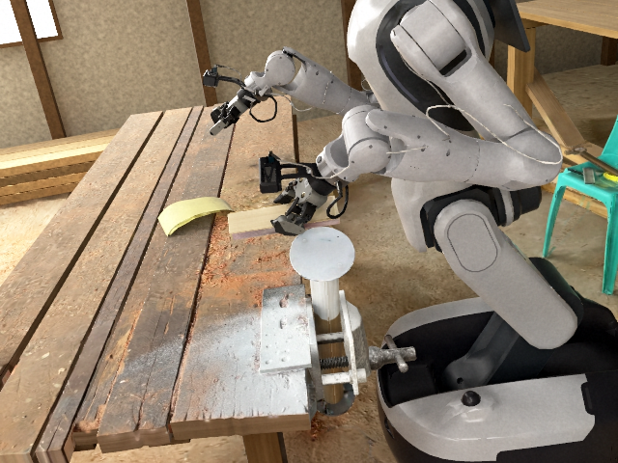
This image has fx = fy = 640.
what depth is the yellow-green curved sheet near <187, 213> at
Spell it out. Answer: one hundred seventy-nine centimetres
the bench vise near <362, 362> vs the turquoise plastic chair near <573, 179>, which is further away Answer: the turquoise plastic chair
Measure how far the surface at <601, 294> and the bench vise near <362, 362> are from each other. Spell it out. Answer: one hundred fifty-nine centimetres
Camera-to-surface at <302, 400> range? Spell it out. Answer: one hundred ten centimetres
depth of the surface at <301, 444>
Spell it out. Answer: two hundred one centimetres
